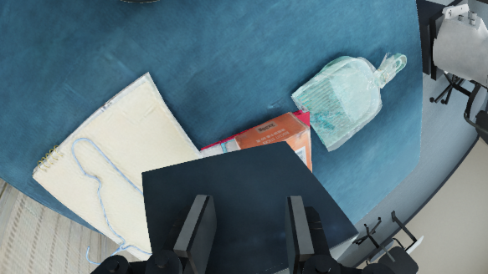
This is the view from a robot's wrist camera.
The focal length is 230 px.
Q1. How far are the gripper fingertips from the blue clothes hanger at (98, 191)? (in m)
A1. The blue clothes hanger at (98, 191) is located 0.272 m from the end effector's fingertips.

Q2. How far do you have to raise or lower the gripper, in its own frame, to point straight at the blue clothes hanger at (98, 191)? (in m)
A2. The up/down offset of the blue clothes hanger at (98, 191) from the tool axis, in the gripper frame, is 0.085 m down.

